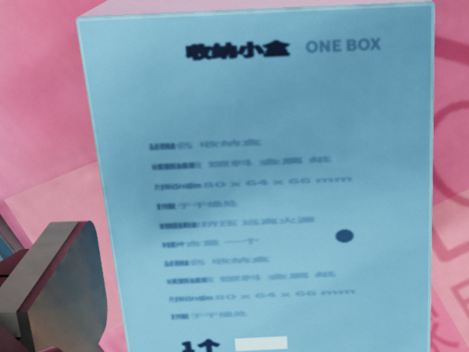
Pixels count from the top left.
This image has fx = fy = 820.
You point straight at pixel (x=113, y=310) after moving 0.068 m to the left and 0.063 m down.
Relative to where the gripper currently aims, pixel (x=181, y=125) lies 0.030 m to the left and 0.018 m up.
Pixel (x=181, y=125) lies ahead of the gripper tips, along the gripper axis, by 0.021 m.
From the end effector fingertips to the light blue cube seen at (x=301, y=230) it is 0.022 m.
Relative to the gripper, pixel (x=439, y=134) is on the right.
